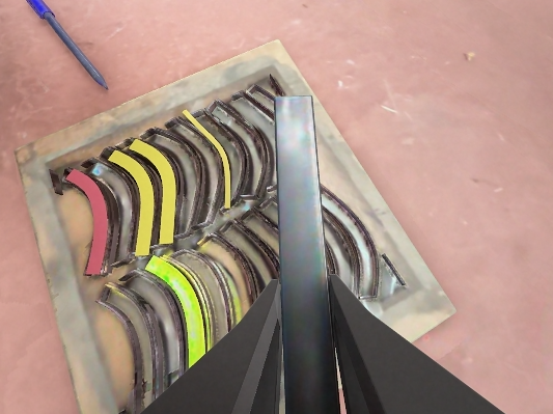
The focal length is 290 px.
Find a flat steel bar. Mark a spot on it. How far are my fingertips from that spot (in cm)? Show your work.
Where the fingertips would meet: at (305, 288), depth ≈ 11.5 cm
Flat steel bar: at (306, 320), depth ≈ 10.9 cm
Ahead = object depth − fingertip depth = 10.9 − 11.5 = -0.6 cm
Right of the fingertips ≈ 0.1 cm
Down from the fingertips ≈ 1.0 cm
Distance = √(ahead² + right² + down²) = √((-0.6)² + 0.1² + 1.0²) = 1.2 cm
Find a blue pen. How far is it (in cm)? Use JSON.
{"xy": [76, 51], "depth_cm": 25.5}
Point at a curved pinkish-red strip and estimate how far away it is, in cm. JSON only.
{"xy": [102, 236], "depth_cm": 19.0}
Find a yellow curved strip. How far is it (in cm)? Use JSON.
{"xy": [213, 139], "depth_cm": 21.1}
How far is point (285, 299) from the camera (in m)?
0.11
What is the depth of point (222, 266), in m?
0.19
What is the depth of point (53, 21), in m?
0.27
